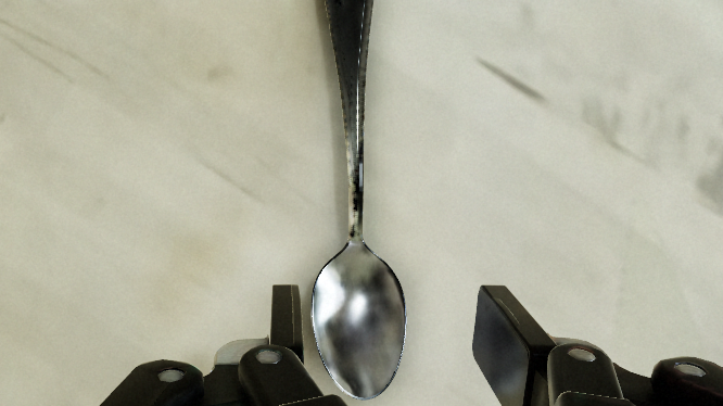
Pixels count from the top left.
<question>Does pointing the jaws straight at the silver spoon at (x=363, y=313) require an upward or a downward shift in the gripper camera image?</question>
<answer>Direction: down.</answer>
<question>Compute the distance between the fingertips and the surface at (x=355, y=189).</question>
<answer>approx 6.7 centimeters</answer>
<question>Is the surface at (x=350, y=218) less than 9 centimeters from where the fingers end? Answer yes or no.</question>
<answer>yes</answer>
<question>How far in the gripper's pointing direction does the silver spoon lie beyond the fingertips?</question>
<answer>Around 5.9 centimeters to go.</answer>
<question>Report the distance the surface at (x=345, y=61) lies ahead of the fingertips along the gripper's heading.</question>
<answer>That'd be 8.1 centimeters.</answer>
